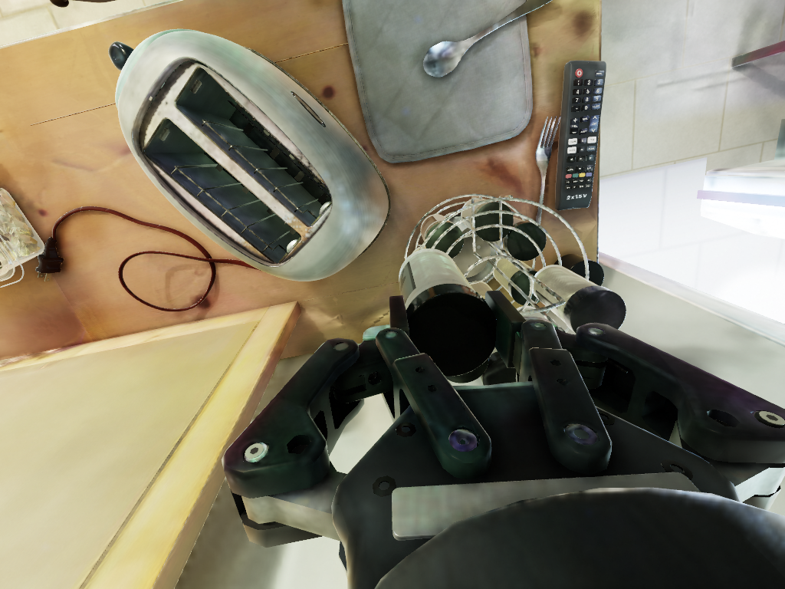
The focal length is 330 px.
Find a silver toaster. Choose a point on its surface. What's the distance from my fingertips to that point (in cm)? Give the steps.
Where the fingertips would meet: at (444, 309), depth ≈ 17.4 cm
Silver toaster: at (203, 103), depth ≈ 31.7 cm
Forward = object depth − fingertip depth = 31.7 − 17.4 = 14.3 cm
Right of the fingertips ≈ -20.6 cm
Down from the fingertips ≈ -18.8 cm
Straight-line distance = √(forward² + right² + down²) = √(14.3² + (-20.6)² + (-18.8)²) = 31.3 cm
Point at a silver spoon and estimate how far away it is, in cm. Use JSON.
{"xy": [448, 51], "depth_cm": 39.9}
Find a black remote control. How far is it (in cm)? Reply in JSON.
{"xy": [588, 109], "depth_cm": 41.1}
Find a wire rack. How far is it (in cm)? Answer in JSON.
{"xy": [486, 258], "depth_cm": 32.2}
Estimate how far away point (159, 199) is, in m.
0.47
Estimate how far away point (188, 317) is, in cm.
53.5
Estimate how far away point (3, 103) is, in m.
0.42
